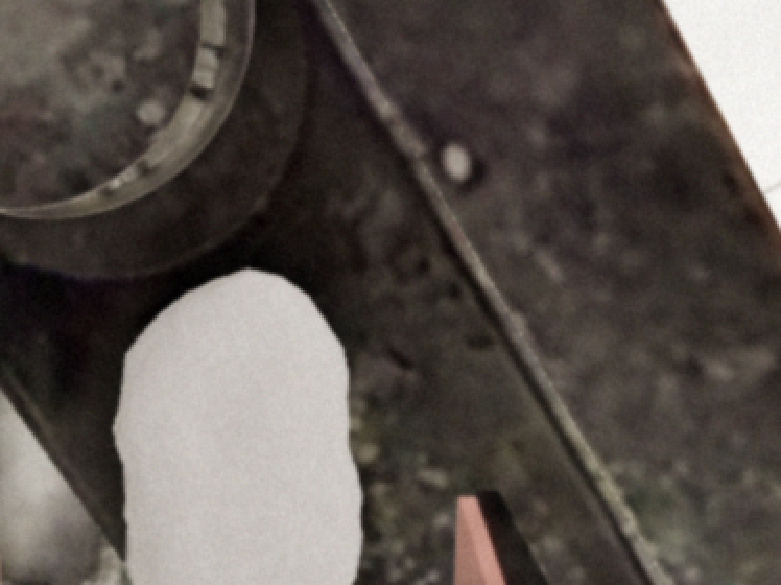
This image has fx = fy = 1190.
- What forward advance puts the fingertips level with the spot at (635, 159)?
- 6mm
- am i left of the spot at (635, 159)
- Yes
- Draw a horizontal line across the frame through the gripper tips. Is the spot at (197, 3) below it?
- No
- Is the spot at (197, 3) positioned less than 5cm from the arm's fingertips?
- No
